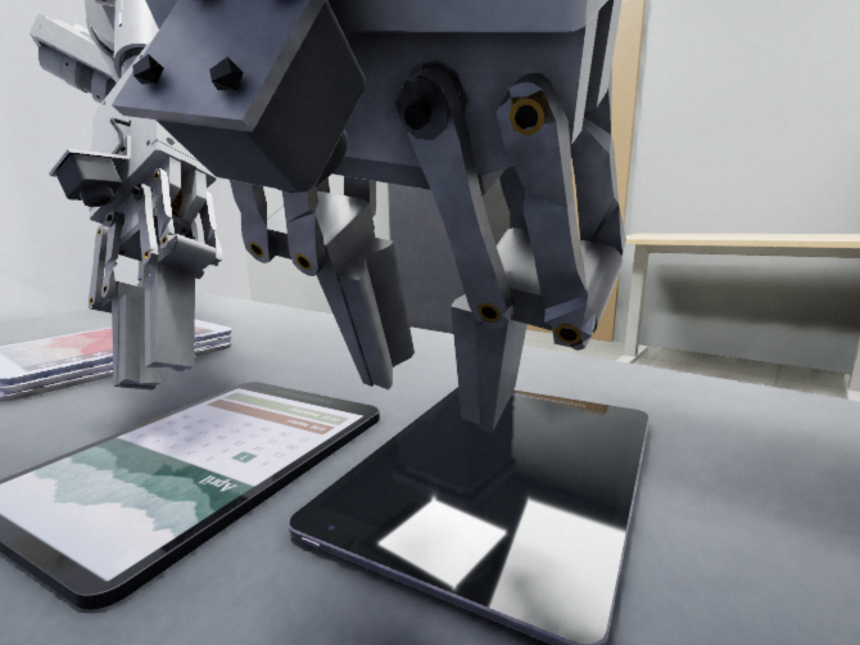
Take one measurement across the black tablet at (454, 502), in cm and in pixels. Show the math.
Real size ≈ 13.3 cm
Edges: (337, 480), (627, 535)
Size in pixels = √((627 − 337)² + (535 − 480)²) = 295 px
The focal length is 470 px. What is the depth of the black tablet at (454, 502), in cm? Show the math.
Depth = focal length × real size / size in pixels = 470 × 13.3 / 295 = 21.2 cm
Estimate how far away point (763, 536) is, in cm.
19.8
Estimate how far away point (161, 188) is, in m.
0.272
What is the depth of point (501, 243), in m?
0.125
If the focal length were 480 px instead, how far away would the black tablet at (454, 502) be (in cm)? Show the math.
Depth = focal length × real size / size in pixels = 480 × 13.3 / 295 = 21.6 cm
